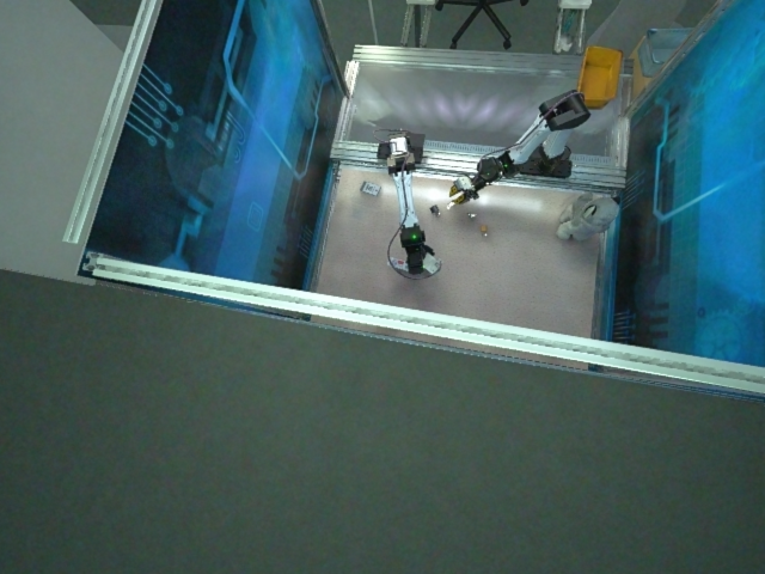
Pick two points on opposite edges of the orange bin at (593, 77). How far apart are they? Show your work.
Real span: about 15.3 cm
Opposite edges: (579, 75), (617, 82)
Span in the image = sqrt((617 - 579)^2 + (82 - 75)^2) = 39 px
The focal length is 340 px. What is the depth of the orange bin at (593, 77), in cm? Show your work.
Depth = focal length * real span / span in the image = 340 * 15.3 / 39 = 133.4 cm
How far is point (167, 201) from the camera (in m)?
0.704
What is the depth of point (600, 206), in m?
1.163
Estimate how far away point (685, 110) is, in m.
1.077
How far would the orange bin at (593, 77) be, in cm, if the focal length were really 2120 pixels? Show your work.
Depth = focal length * real span / span in the image = 2120 * 15.3 / 39 = 831.7 cm
